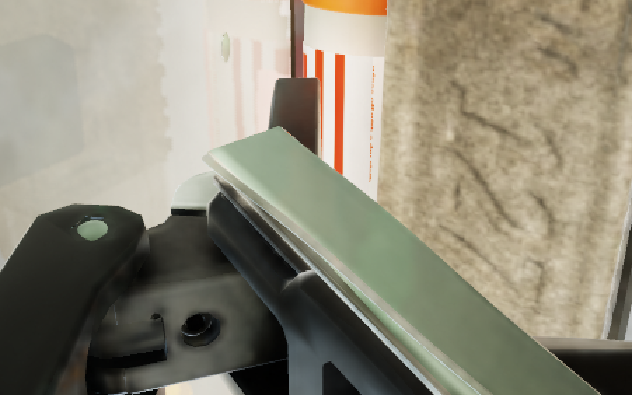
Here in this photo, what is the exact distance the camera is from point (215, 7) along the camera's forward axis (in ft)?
0.581

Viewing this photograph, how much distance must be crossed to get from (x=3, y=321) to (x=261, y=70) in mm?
111

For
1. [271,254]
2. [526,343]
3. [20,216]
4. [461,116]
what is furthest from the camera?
[461,116]

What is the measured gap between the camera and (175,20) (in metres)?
0.165

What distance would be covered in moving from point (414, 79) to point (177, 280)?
0.297 feet

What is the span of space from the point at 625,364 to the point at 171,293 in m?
0.051

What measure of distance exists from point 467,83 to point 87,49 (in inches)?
3.02

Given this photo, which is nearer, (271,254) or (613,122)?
(271,254)

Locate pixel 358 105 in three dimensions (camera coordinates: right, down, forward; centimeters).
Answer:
(0.9, -2.0, 21.4)

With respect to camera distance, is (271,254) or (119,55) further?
(119,55)

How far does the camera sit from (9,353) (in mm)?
95

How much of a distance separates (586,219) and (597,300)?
18mm

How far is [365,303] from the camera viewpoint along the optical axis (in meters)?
0.090

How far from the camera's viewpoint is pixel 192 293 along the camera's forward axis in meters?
0.117

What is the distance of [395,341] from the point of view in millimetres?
86

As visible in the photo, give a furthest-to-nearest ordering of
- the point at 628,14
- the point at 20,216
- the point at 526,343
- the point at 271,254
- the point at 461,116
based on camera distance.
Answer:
the point at 461,116
the point at 628,14
the point at 20,216
the point at 271,254
the point at 526,343

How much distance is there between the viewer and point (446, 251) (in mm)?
207

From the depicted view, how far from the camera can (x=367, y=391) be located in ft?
0.295

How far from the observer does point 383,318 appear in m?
0.088

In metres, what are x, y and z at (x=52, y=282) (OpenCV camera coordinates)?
(-0.028, 0.009, 0.106)

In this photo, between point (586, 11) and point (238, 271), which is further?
point (586, 11)

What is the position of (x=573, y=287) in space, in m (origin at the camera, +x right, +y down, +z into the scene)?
(0.052, 0.018, 0.199)

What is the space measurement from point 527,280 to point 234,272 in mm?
101
